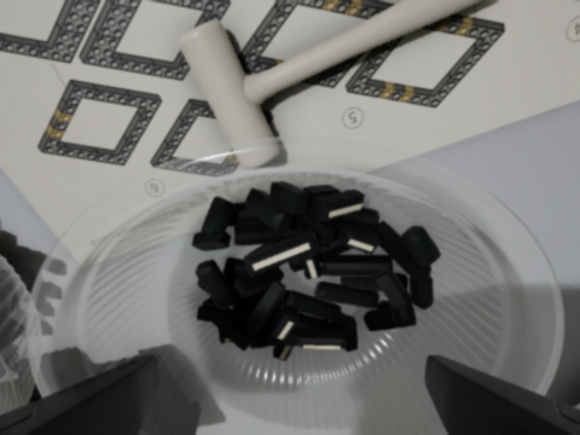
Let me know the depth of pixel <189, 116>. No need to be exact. 13 cm
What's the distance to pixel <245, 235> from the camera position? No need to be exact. 14 cm
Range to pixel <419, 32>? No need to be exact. 12 cm
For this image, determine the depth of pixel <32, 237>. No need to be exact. 15 cm
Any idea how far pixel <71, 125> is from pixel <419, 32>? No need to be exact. 13 cm
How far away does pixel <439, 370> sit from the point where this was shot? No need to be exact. 10 cm
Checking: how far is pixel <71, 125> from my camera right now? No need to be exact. 13 cm
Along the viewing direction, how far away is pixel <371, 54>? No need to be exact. 12 cm
